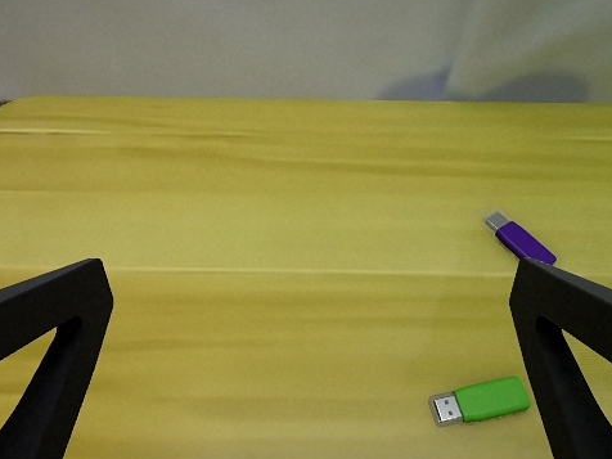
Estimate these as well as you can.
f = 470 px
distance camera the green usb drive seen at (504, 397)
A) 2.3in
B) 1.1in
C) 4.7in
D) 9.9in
D
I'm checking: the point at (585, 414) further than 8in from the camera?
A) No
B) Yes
A
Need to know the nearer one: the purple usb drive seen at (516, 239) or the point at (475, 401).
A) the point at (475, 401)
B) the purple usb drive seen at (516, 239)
A
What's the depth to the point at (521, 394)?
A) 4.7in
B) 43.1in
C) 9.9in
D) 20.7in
C
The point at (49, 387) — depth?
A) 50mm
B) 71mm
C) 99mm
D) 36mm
C
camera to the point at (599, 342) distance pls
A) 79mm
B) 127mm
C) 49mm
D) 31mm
A
